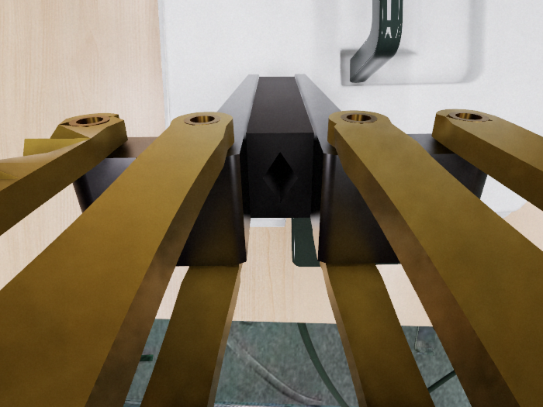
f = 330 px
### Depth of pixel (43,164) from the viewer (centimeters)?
Somewhere near 3.8 cm.

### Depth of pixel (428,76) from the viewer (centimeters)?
Somewhere near 14.3 cm.

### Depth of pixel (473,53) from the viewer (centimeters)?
Somewhere near 13.8 cm.

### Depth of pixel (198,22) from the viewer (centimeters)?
Somewhere near 13.3 cm.

